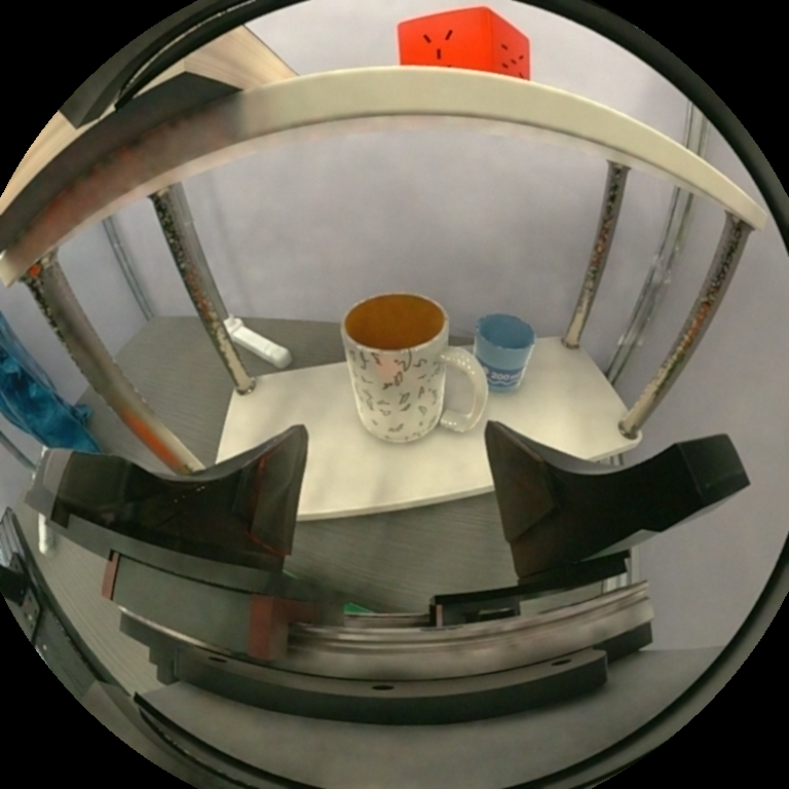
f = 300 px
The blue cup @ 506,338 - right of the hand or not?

yes

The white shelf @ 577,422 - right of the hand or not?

yes

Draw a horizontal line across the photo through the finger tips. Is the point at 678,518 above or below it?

below

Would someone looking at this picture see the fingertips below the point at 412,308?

yes

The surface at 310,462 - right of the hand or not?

no

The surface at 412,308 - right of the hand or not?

yes

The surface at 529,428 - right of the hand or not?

yes

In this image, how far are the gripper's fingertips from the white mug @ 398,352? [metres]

0.082m

